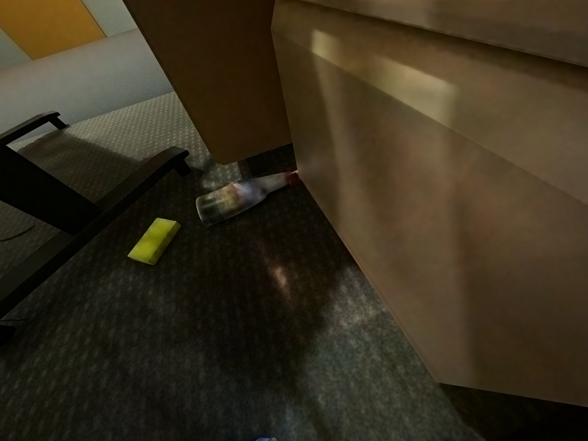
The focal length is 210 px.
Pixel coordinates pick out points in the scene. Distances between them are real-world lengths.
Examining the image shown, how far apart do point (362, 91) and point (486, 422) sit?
1.370ft

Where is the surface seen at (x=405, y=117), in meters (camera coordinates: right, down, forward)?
(0.065, -0.059, 0.118)

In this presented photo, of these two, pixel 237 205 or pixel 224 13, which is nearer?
pixel 224 13

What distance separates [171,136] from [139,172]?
0.334 metres

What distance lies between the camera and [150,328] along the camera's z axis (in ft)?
1.320

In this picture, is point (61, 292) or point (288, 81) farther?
point (61, 292)

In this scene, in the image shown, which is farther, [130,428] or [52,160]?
[52,160]

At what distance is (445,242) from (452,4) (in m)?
0.114

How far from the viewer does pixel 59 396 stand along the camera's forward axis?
1.184ft

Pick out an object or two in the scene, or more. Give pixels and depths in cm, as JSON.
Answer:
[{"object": "bottle", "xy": [242, 200], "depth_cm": 49.7}, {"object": "yellow sponge", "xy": [145, 253], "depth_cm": 48.3}]

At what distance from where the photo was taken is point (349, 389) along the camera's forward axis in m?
0.301

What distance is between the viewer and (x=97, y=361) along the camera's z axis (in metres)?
0.384

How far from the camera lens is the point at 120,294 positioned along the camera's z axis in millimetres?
457

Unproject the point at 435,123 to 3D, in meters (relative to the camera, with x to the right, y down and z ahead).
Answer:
(0.071, -0.048, 0.103)

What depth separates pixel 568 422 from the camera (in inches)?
9.42

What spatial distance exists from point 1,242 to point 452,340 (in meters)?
1.122

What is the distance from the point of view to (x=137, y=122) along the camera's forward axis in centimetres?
96.6

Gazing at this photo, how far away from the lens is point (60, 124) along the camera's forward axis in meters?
1.062
